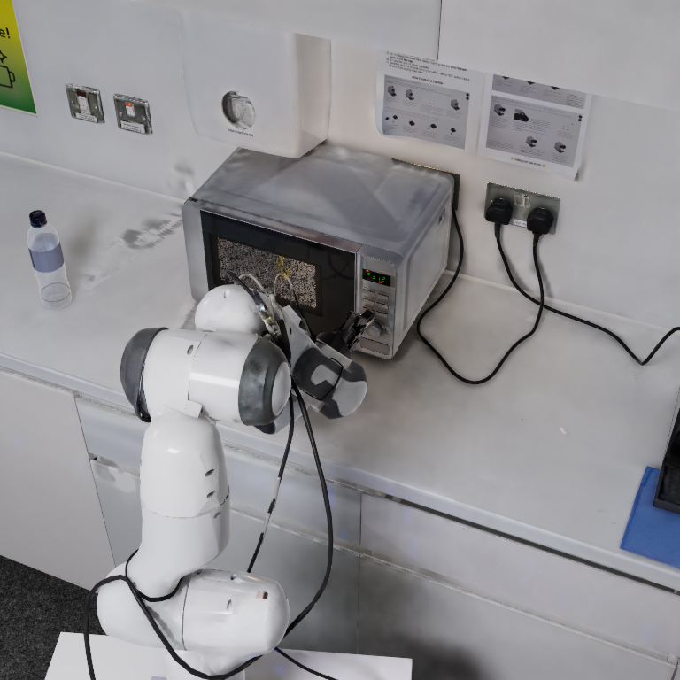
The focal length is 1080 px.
<question>quick check: pixel 220,377 or the water bottle at 53,268 closer to cam?
Options: the water bottle at 53,268 | pixel 220,377</question>
<answer>pixel 220,377</answer>
<question>What's the camera depth reading for the socket at 502,193?
Options: 1.47 meters | 2.09 meters</question>
<answer>2.09 meters</answer>
<question>Where along the depth axis is the black plug at 537,224, counting from the camera?
Options: 0.42 meters | 0.72 meters | 2.08 meters | 1.22 meters</question>
<answer>2.08 meters</answer>
<question>What is the Euclidean distance between the water bottle at 53,268 and the socket at 502,193?
Options: 0.89 meters | 0.33 meters | 0.20 meters | 0.54 meters</question>
<answer>0.89 meters</answer>
